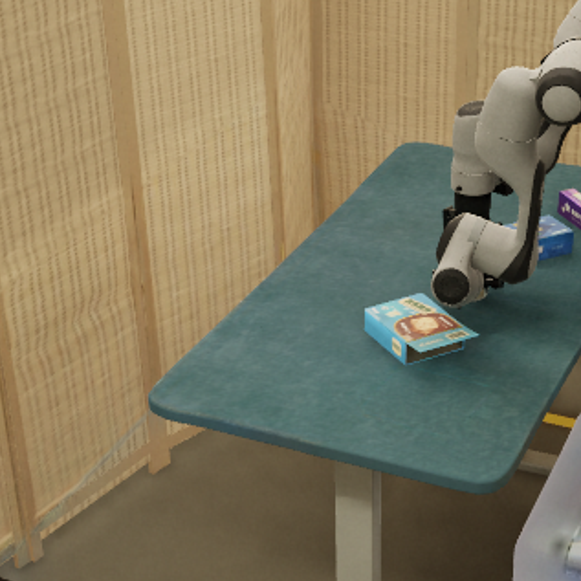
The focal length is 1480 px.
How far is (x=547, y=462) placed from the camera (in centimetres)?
391.5

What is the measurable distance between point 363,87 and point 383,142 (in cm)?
17.2

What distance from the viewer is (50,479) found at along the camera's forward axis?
3.62m

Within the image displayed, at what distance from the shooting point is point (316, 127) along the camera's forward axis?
446.1cm

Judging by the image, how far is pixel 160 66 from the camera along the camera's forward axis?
3556 millimetres

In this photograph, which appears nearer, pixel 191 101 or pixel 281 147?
pixel 191 101

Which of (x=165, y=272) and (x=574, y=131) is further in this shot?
(x=574, y=131)

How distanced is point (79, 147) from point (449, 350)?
1.04m

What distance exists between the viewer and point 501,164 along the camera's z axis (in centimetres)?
267.2

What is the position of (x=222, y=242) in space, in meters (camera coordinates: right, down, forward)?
(-0.178, -0.125, 3.897)

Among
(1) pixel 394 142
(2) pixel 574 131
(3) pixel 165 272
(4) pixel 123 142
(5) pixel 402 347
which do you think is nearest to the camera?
(5) pixel 402 347

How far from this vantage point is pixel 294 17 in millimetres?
4080

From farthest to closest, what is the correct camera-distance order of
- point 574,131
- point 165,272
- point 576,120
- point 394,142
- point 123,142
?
1. point 394,142
2. point 574,131
3. point 165,272
4. point 123,142
5. point 576,120

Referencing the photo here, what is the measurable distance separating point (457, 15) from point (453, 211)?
120.4cm

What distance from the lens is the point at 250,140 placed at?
3.85 metres

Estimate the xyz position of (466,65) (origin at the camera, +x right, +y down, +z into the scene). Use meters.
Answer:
(0.495, -0.634, 4.168)

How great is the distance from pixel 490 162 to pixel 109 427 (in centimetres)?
147.7

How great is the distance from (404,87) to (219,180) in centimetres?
75.5

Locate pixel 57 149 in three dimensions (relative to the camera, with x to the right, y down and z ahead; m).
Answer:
(-0.528, -0.320, 3.361)

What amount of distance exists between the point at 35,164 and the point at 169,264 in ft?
1.91

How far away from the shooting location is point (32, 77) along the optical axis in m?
3.24

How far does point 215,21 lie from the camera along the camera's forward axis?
3638 mm

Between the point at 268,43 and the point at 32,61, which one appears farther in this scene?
the point at 268,43
